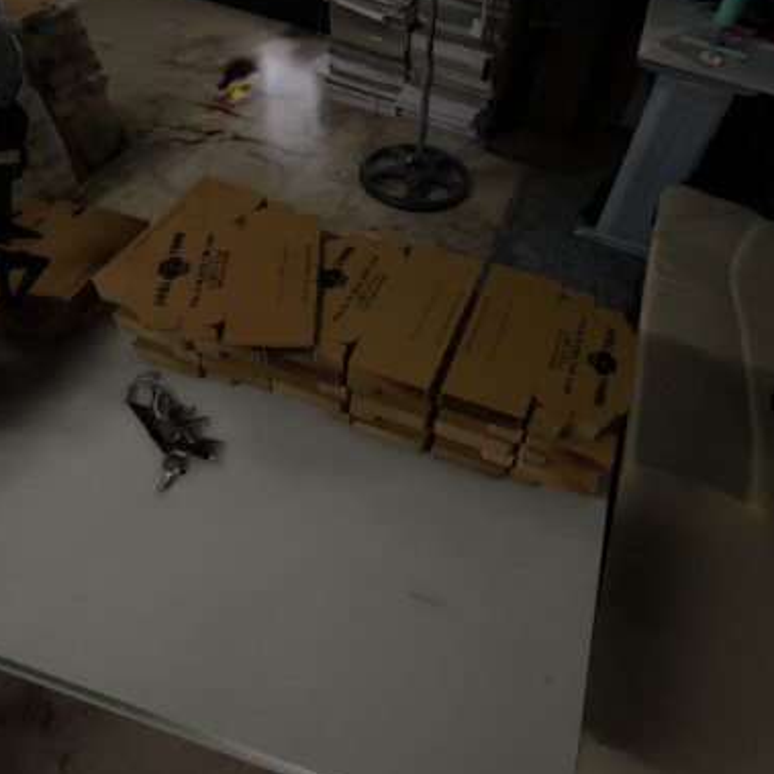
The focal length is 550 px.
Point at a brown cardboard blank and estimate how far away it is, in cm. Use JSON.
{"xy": [182, 266], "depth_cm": 70.3}
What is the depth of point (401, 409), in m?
0.695
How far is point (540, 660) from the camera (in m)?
0.623
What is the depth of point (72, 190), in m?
2.066
